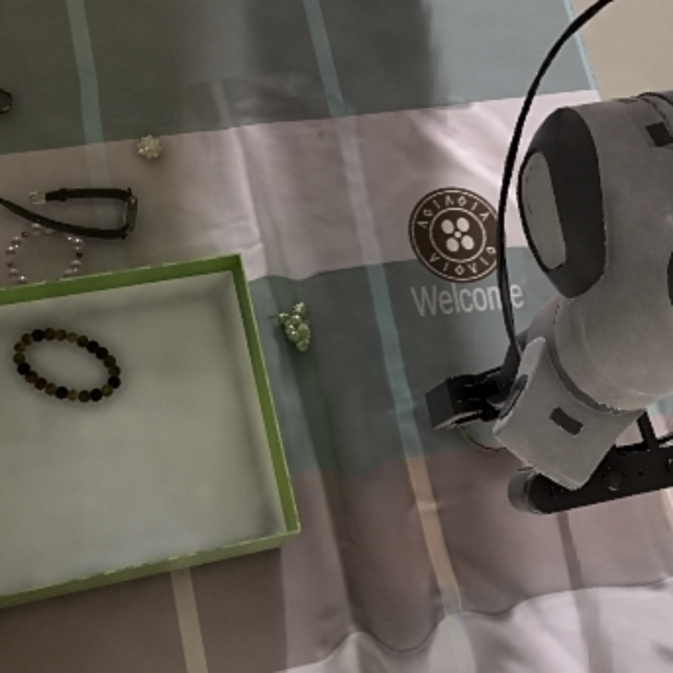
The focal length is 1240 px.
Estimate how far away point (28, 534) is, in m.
0.87
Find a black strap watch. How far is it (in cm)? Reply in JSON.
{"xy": [87, 193], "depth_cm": 96.0}
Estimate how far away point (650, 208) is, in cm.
67.5
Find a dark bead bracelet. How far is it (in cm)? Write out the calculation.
Pixel: (24, 371)
Edge pixels: (13, 348), (121, 384)
Size in pixels = √((121 − 13)² + (384 − 348)²) = 114 px
Actual size ≈ 8.3 cm
Distance from the camera = focal length × actual size ÷ size in pixels = 1240 × 8.3 ÷ 114 = 90.3 cm
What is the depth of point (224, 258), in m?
0.91
